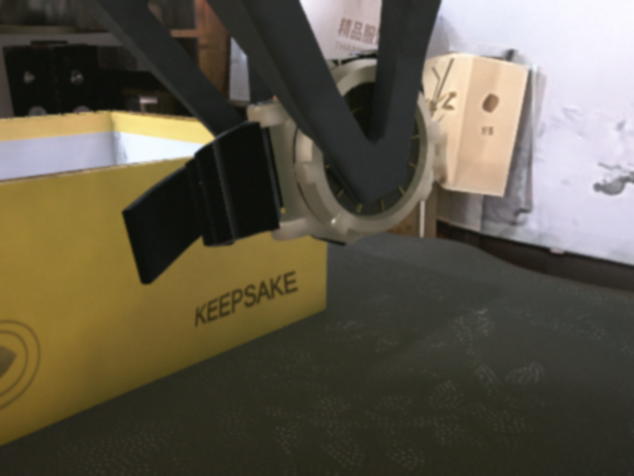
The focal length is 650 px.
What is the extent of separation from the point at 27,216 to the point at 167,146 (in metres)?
0.246

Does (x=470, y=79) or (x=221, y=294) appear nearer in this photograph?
(x=221, y=294)

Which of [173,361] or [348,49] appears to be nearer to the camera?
[173,361]

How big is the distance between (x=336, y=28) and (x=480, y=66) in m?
0.372

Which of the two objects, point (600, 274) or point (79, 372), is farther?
point (600, 274)

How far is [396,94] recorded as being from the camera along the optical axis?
5.99 inches

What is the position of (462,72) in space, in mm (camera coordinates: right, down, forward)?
(358, -407, 1592)

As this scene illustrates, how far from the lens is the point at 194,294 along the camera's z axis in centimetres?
33.6

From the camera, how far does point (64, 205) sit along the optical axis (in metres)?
0.272

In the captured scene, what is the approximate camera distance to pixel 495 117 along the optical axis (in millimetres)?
1627

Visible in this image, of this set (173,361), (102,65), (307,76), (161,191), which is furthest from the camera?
(102,65)

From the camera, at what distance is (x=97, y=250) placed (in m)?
0.288

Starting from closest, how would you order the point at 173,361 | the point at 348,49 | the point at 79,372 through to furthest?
the point at 79,372, the point at 173,361, the point at 348,49

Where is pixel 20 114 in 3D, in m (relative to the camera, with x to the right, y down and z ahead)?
(-0.574, -0.239, 1.259)

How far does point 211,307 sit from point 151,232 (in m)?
0.186

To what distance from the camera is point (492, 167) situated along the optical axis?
64.30 inches

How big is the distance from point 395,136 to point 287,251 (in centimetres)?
22.9

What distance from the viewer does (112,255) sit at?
0.968 feet

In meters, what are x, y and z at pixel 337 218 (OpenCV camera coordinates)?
(0.005, -0.005, 0.156)

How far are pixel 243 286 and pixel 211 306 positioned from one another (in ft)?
0.075

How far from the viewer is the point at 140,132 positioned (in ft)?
1.706

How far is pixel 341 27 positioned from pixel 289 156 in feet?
4.853

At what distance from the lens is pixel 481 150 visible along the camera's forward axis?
162.3 centimetres
